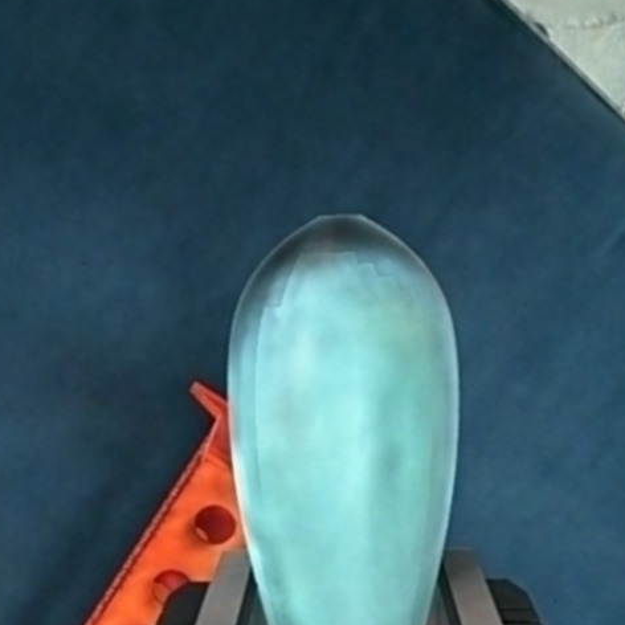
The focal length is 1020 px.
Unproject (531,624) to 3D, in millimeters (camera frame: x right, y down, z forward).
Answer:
(29, 41, 130)

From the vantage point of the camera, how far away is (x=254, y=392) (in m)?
0.126

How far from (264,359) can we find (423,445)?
22 millimetres

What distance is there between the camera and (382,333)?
4.79 inches

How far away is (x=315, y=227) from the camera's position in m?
0.130

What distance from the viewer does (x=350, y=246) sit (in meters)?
0.126

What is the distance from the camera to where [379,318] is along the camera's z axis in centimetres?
12.2

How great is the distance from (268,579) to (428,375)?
3.5 cm

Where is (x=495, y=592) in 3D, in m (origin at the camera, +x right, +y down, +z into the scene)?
(0.026, 0.040, 0.141)

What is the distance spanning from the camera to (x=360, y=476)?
12.2 cm

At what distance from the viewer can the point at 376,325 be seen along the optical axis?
0.122m

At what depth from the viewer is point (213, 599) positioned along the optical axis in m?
0.131

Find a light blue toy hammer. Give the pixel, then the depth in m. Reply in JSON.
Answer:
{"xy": [359, 436], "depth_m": 0.121}

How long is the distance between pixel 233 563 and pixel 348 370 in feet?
0.132
